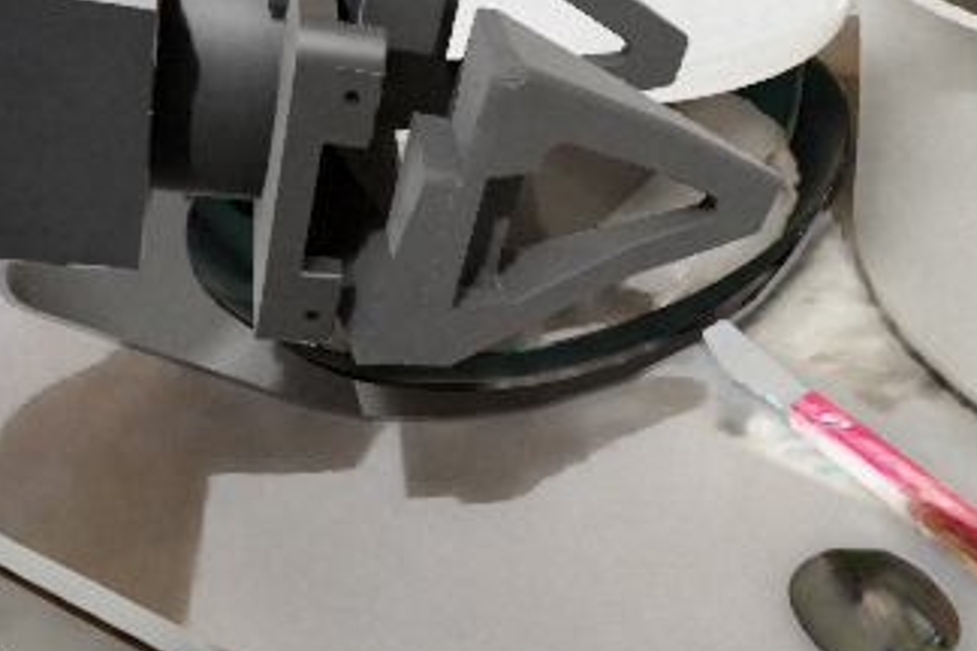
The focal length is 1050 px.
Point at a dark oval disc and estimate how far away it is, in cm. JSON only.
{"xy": [869, 619], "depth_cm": 30.3}
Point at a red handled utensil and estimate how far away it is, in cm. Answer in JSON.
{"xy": [836, 438], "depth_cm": 35.7}
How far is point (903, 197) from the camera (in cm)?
37.2
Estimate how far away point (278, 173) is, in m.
0.169
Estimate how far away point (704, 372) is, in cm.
41.2
